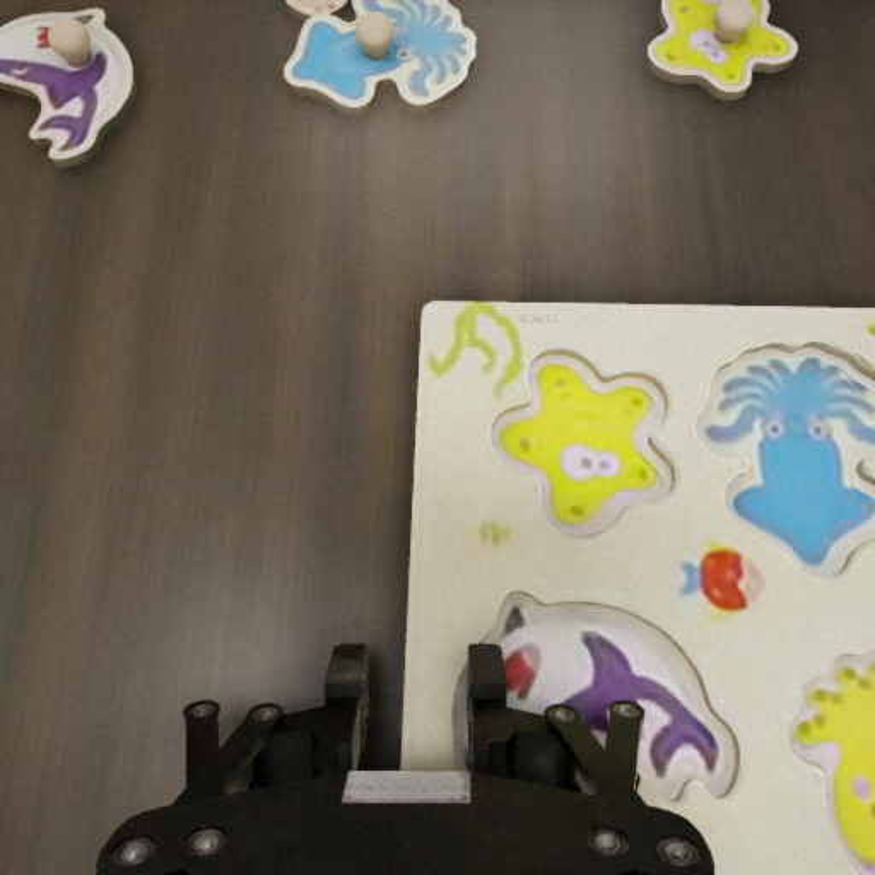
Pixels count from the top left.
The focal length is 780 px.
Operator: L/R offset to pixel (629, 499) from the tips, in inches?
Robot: right 2.2
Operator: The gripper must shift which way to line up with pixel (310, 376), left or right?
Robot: left
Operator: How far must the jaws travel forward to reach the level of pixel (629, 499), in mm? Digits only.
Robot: 30
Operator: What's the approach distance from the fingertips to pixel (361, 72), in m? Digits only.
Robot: 0.113
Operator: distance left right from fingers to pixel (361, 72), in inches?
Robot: left 0.8
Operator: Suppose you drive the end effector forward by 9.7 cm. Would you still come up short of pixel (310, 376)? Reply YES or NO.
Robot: NO.
